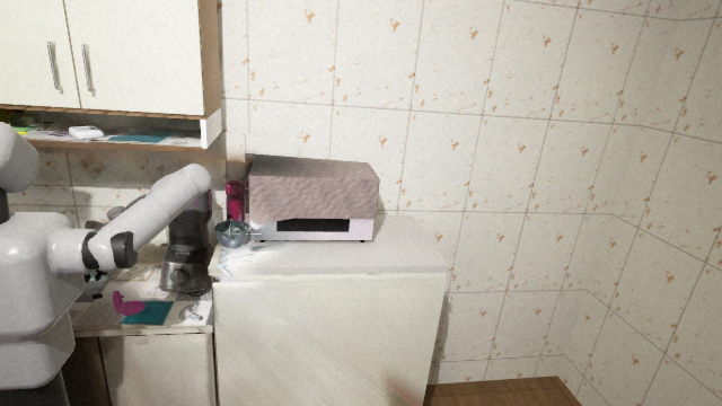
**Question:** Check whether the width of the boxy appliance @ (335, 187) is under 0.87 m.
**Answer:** Yes

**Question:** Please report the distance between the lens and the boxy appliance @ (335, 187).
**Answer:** 1.36 m

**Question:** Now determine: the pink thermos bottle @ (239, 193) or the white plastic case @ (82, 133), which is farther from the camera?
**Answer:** The pink thermos bottle

